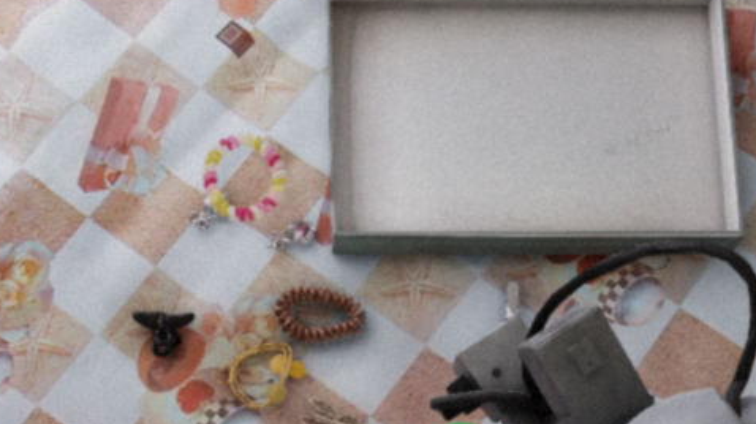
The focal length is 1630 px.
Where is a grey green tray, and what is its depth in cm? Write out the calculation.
Position in the image: (427, 59)
Endpoints: (329, 113), (733, 113)
Apparent span = 733 - 329 = 404 px
Real span ≈ 30.4 cm
Depth = focal length * real span / apparent span = 1630 * 30.4 / 404 = 122.7 cm
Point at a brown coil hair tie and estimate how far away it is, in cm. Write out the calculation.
Position in the image: (309, 336)
Endpoints: (273, 310), (365, 319)
Apparent span = sqrt((365 - 273)^2 + (319 - 310)^2) = 92 px
Real span ≈ 6.6 cm
Depth = focal length * real span / apparent span = 1630 * 6.6 / 92 = 116.9 cm
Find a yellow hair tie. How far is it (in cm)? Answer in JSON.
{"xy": [277, 363], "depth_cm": 117.5}
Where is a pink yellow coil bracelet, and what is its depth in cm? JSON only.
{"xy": [211, 174], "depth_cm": 121.7}
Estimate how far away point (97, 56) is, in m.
1.257
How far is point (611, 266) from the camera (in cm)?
83.4
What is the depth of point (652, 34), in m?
1.265
